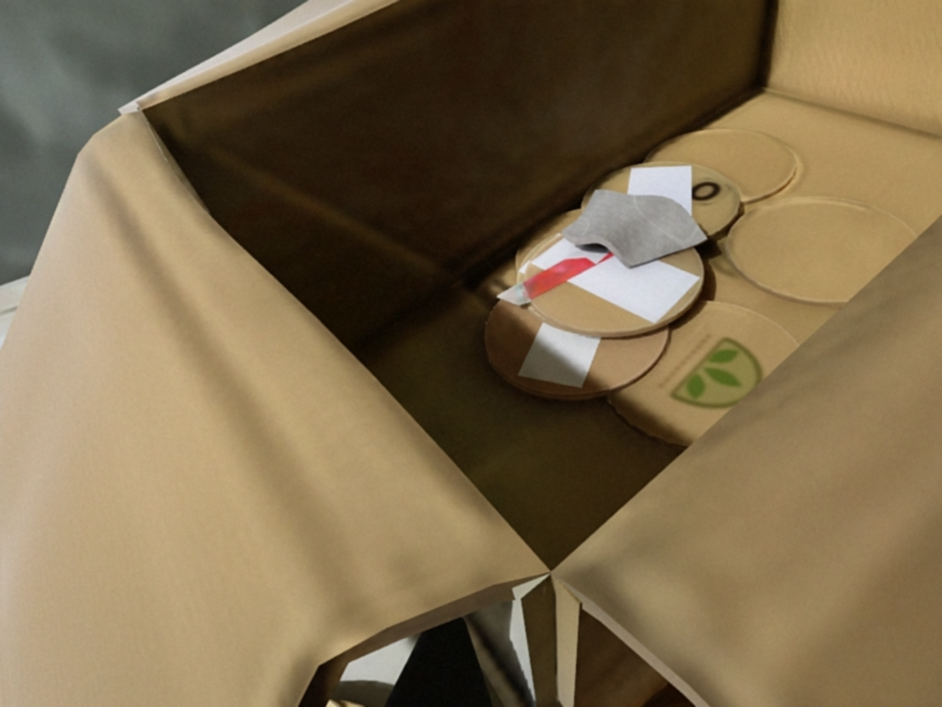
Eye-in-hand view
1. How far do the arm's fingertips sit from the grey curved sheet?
Approx. 149 millimetres
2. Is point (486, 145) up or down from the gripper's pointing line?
Up
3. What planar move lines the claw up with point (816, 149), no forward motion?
Right 137 millimetres / up 57 millimetres
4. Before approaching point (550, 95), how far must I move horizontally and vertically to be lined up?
Right 30 millimetres / up 76 millimetres
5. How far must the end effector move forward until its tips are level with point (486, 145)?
Approx. 140 millimetres
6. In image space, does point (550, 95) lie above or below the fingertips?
Above
